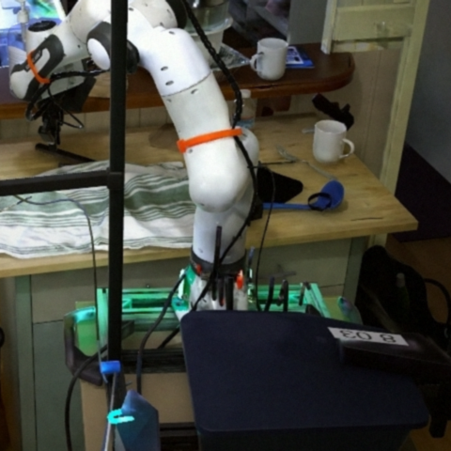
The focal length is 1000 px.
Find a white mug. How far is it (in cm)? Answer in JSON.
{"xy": [272, 56], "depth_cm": 275.0}
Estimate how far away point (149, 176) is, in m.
2.561
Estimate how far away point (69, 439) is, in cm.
204.7
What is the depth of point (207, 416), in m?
1.714
